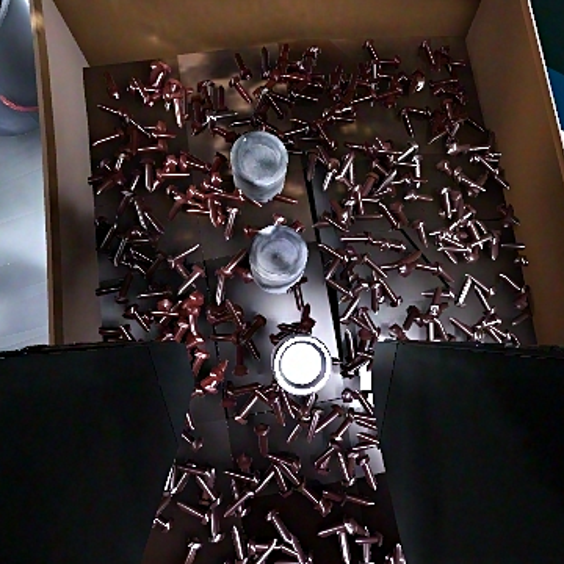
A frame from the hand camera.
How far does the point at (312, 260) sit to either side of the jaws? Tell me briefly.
It comes to 0.7 cm right.

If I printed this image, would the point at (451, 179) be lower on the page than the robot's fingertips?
No.

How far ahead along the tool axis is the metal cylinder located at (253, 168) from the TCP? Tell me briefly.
Around 7.2 cm to go.

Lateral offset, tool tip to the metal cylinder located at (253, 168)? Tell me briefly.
Close to 1.2 cm left.

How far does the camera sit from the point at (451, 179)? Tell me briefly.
It's 16.3 cm away.

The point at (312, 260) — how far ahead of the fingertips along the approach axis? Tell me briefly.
Looks like 6.5 cm.

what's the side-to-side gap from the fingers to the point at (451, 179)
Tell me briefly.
Approximately 6.1 cm right.

